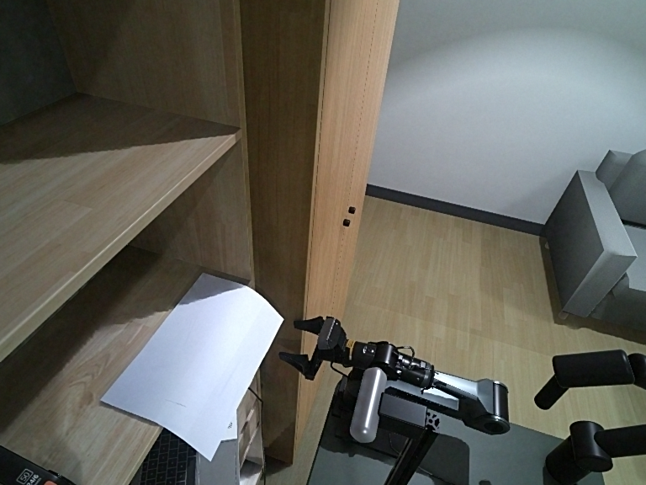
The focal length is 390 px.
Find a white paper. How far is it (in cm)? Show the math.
Location: (198, 362)
Edge pixels: (158, 424), (237, 282)
Size in pixels = √((237 − 158)² + (424 − 282)²) = 162 px
True size ≈ 29.0 cm
Distance from the camera = focal length × true size ÷ size in pixels = 390 × 29.0 ÷ 162 = 69.8 cm
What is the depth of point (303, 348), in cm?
108.6
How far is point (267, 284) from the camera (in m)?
0.924
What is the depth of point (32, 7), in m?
0.682
